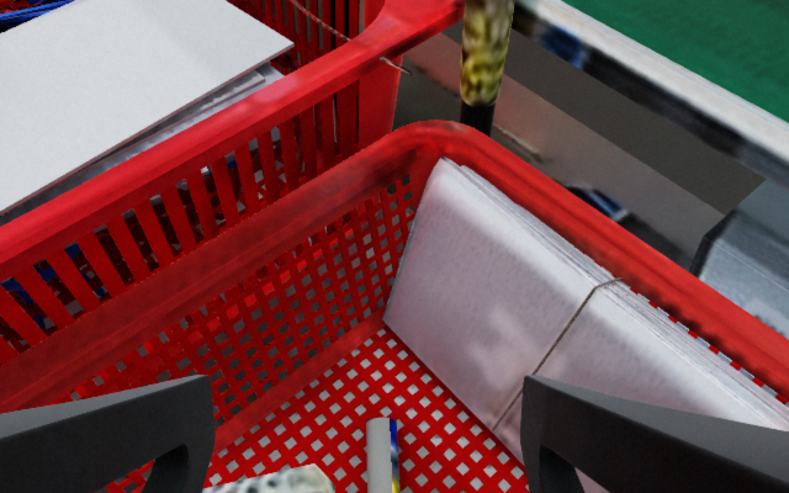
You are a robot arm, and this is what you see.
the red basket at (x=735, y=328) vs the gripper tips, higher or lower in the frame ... higher
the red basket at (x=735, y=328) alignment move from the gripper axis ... 12 cm right, 2 cm down
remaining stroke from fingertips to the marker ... 11 cm
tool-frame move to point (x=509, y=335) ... 5 cm right, 4 cm down, 12 cm forward
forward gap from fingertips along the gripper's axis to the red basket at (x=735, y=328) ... 8 cm
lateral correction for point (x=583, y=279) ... 7 cm right
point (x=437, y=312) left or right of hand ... right
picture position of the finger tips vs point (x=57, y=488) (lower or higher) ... higher
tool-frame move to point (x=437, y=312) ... 2 cm right, 4 cm down, 15 cm forward
